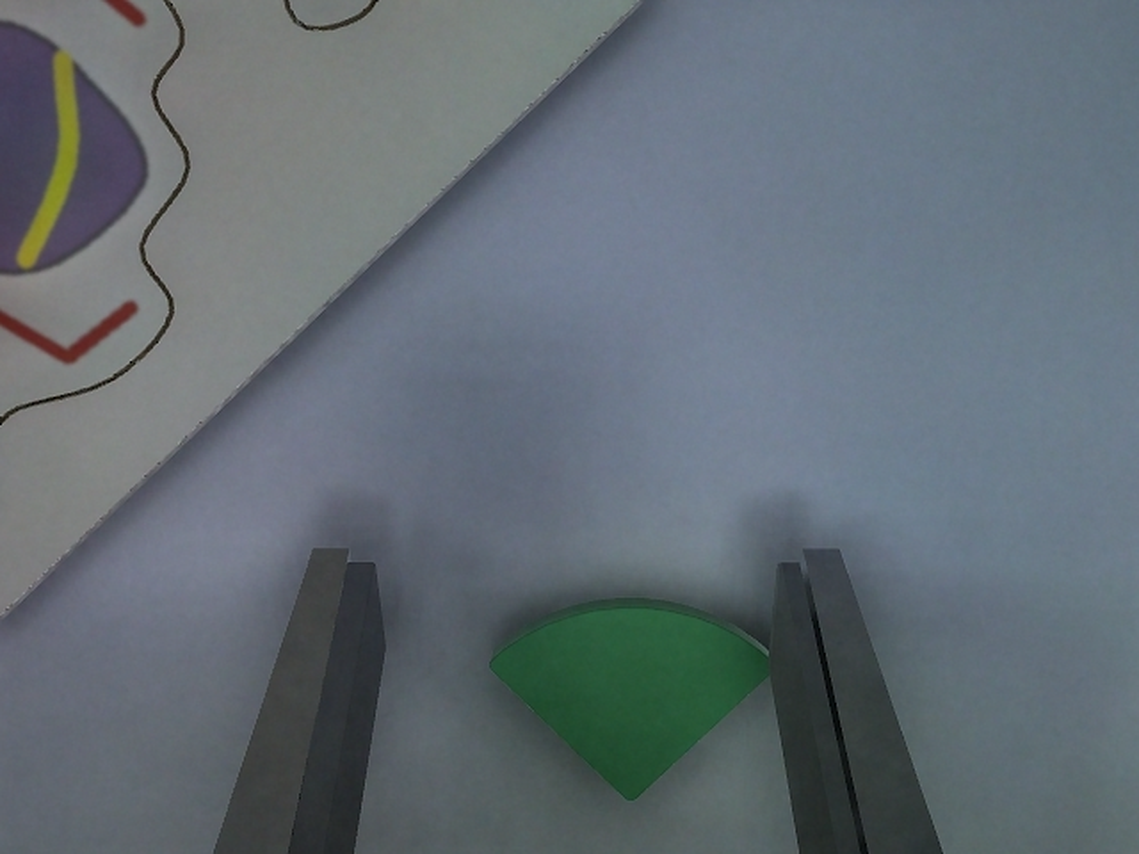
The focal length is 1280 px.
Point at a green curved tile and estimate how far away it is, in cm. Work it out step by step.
Pixel: (627, 723)
Opposite edges: (574, 605), (704, 735)
Size in pixels = √((704 − 574)² + (735 − 605)²) = 184 px
Real size ≈ 2.3 cm
Distance = focal length × real size ÷ size in pixels = 1280 × 2.3 ÷ 184 = 16.0 cm
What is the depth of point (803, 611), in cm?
13.4
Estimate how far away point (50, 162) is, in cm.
14.7
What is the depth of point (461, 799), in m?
0.165
